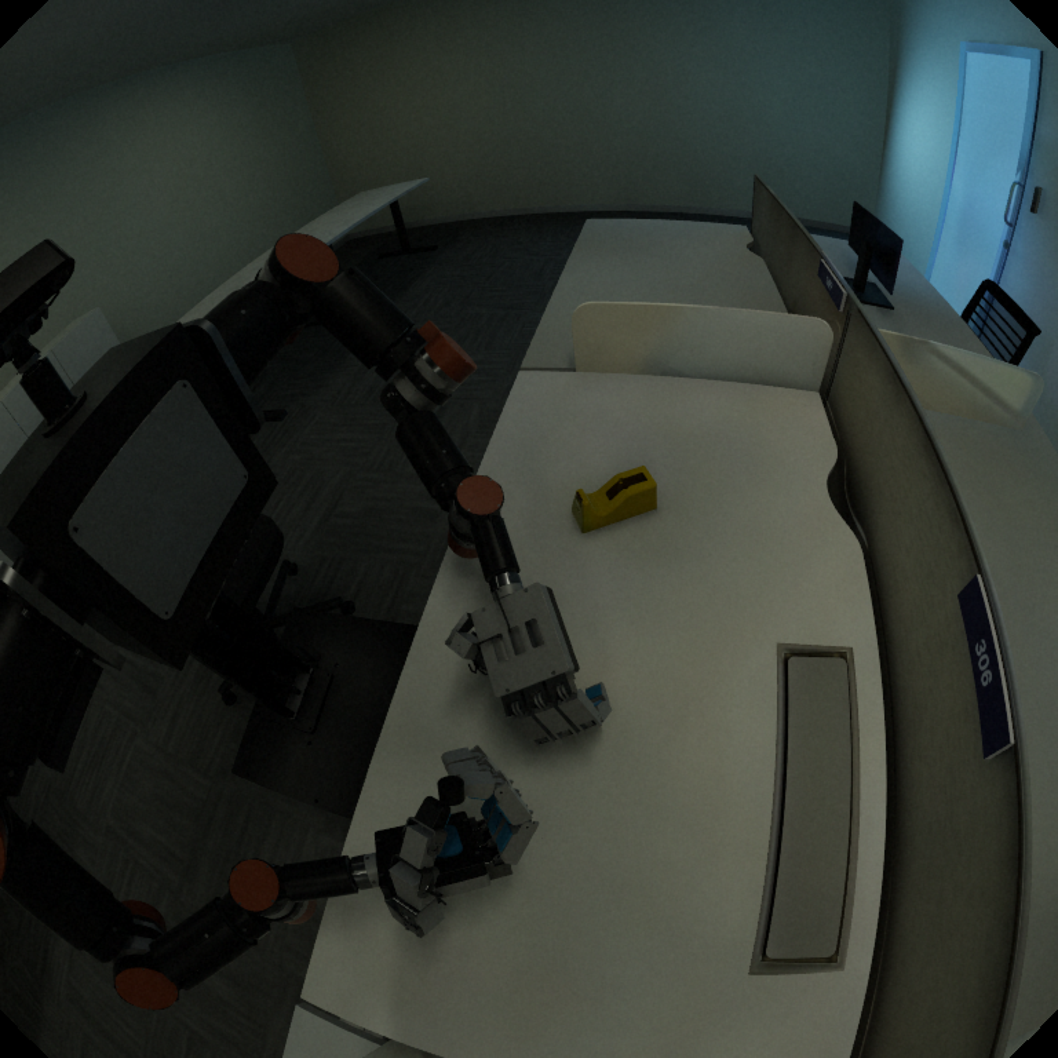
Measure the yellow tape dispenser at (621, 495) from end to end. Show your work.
Physical size ≈ 16.3 cm
Edges: (571, 513), (656, 484)
Apparent size = sqrt((656 - 571)^2 + (513 - 484)^2) = 90 px
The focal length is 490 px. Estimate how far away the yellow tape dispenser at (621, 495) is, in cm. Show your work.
Distance from the camera = focal length * physical size / apparent size = 490 * 16.3 / 90 = 88.7 cm
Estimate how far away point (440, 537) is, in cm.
188.7
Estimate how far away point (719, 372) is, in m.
1.09
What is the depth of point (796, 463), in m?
0.91
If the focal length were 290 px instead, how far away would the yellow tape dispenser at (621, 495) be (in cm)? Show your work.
Distance from the camera = focal length * physical size / apparent size = 290 * 16.3 / 90 = 52.5 cm
